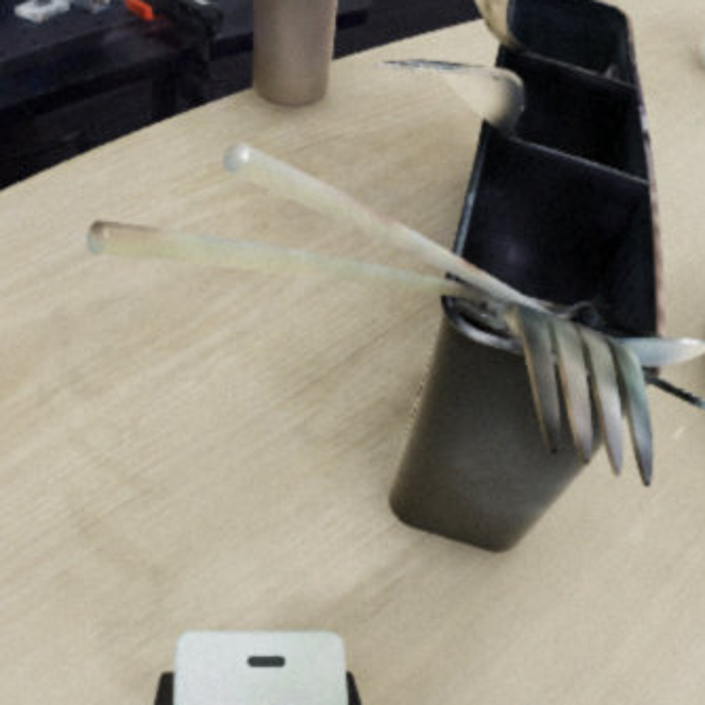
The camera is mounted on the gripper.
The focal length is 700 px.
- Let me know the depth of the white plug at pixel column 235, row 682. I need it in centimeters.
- ~13.8 cm
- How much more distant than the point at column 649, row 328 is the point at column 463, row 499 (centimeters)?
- ~4.2 cm
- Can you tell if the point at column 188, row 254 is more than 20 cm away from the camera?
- no
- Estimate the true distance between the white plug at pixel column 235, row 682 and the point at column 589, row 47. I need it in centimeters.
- ~35.0 cm
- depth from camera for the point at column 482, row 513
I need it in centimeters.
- ~23.3 cm
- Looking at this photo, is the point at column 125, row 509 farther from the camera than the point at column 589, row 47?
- no
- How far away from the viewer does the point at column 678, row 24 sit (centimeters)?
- ~62.4 cm
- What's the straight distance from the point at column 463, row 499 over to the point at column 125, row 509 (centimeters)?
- ~12.2 cm
